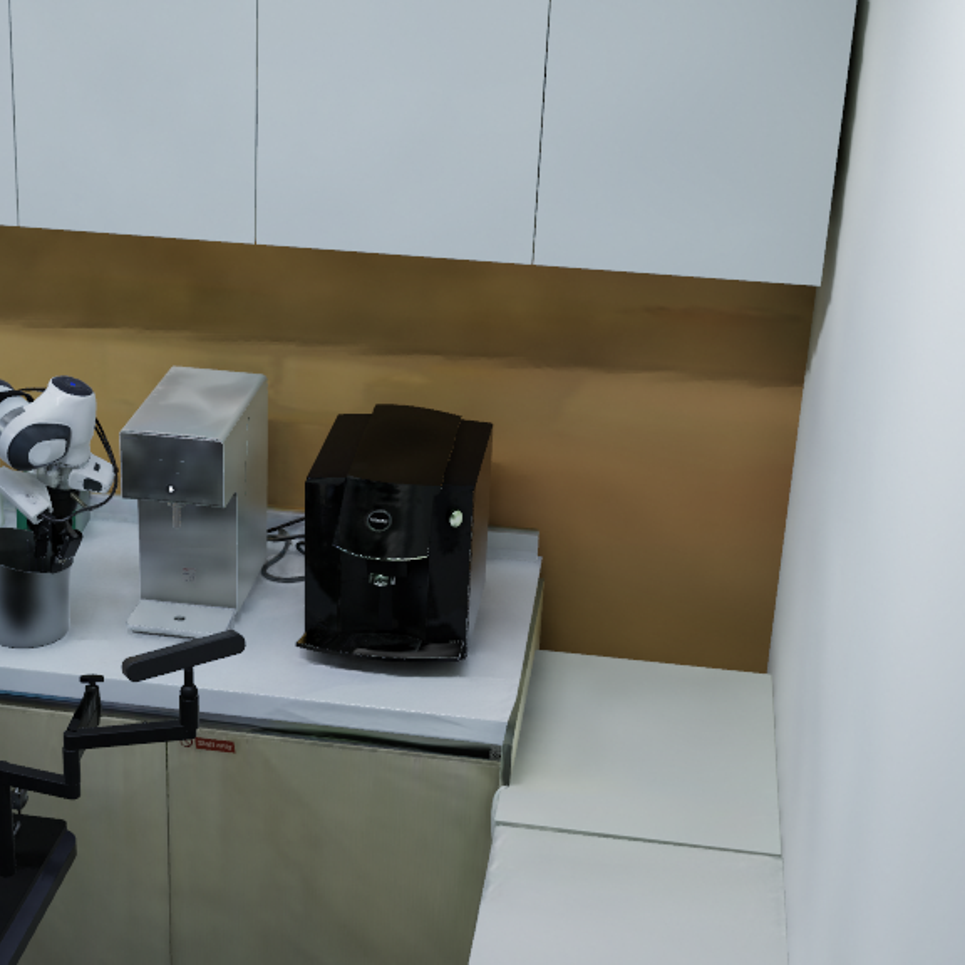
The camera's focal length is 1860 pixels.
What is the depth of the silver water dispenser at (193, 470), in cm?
333.4
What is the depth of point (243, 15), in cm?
294.3
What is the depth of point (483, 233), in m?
3.01
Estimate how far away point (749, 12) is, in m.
2.82
